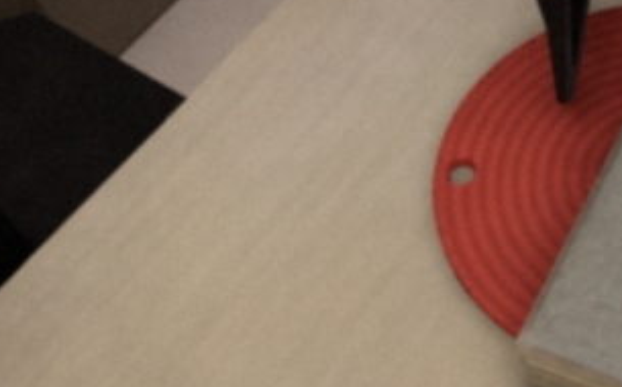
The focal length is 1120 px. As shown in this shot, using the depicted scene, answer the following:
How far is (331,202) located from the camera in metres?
0.468

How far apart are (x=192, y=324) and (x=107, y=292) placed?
45 millimetres

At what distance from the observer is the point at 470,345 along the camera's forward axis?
1.358 ft

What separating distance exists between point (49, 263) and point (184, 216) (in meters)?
0.062

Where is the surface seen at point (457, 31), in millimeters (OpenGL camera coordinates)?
(67, 74, -504)

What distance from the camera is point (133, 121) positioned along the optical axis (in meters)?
1.240

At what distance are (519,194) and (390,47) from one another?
0.349ft

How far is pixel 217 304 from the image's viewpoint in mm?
455

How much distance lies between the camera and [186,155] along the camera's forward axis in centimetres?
50.5

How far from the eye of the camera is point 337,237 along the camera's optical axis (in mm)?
458

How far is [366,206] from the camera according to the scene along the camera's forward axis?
462mm

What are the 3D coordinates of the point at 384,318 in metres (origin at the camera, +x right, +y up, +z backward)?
(0.028, -0.048, -0.430)

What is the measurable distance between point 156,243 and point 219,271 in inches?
1.38

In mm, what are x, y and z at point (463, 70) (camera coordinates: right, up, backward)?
(68, 54, -490)

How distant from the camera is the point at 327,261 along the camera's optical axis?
0.452 m

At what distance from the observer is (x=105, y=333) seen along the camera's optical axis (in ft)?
1.515

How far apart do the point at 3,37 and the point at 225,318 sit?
1.021 meters

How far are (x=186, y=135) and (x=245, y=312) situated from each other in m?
0.102
